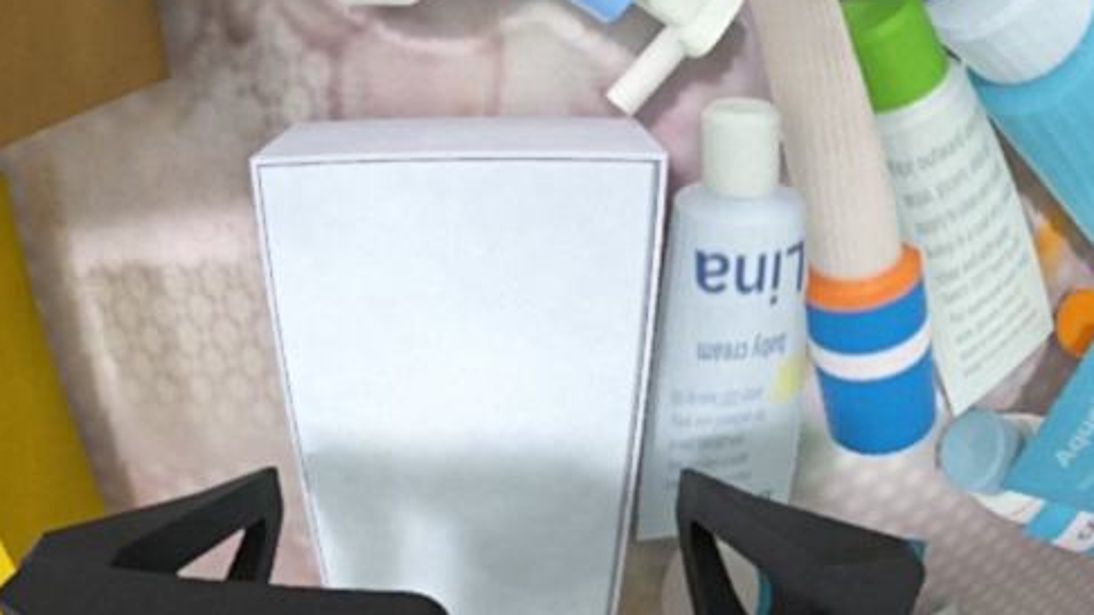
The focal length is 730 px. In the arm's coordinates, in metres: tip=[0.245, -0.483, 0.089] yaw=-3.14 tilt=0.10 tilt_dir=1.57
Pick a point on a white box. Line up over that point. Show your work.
White box: pixel (451, 296)
Going straight down, the gripper lands at: (479, 457)
Error right in the image ~ -0.006 m
Error up in the image ~ 0.046 m
Image right, in the arm's axes = (cos(yaw), sin(yaw)) = (cos(-3.14), sin(-3.14)) = (-1.000, -0.002)
Image up, in the arm's axes = (-sin(yaw), cos(yaw)) = (0.002, -1.000)
Move = error right * image right + error up * image up = -0.006 * (-1.000, -0.002) + 0.046 * (0.002, -1.000) = (0.006, -0.046) m
New position = tip + move = (0.245, -0.483) + (0.006, -0.046) = (0.251, -0.529) m
Distance to move = sqrt(0.006**2 + (-0.046)**2) = 0.046 m
Lined up before the move (within 0.02 m)? 0.046 >= 0.02, so no
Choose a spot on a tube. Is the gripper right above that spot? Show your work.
Tube: pixel (890, 372)
Going straight down, the gripper lands at: (479, 457)
Error right in the image ~ 0.114 m
Error up in the image ~ 0.023 m
Image right, in the arm's axes = (cos(yaw), sin(yaw)) = (cos(-3.14), sin(-3.14)) = (-1.000, -0.002)
Image up, in the arm's axes = (-sin(yaw), cos(yaw)) = (0.002, -1.000)
Move = error right * image right + error up * image up = 0.114 * (-1.000, -0.002) + 0.023 * (0.002, -1.000) = (-0.114, -0.023) m
New position = tip + move = (0.245, -0.483) + (-0.114, -0.023) = (0.131, -0.506) m
Distance to move = sqrt((-0.114)**2 + (-0.023)**2) = 0.116 m
Lined up (within 0.02 m)? 0.116 >= 0.02, so no
